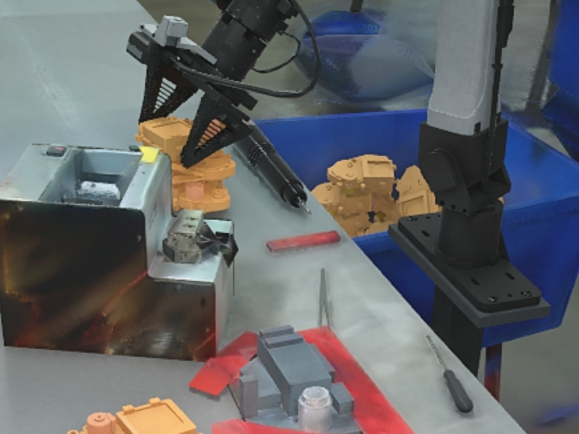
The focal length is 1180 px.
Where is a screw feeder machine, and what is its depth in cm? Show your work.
Pixel: (103, 280)
Endpoints: (103, 354), (119, 149)
Apparent size = sqrt((119 - 103)^2 + (354 - 149)^2) = 206 px
Real size ≈ 18.7 cm
Distance from the camera = focal length * real size / apparent size = 1180 * 18.7 / 206 = 107.1 cm
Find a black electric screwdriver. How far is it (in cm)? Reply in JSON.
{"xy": [248, 147], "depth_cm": 139.7}
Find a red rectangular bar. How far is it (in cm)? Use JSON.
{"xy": [316, 240], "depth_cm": 124.7}
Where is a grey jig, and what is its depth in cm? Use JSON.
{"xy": [282, 380], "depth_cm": 97.0}
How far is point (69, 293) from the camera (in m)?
1.008
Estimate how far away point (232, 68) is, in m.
1.249
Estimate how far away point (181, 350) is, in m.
1.034
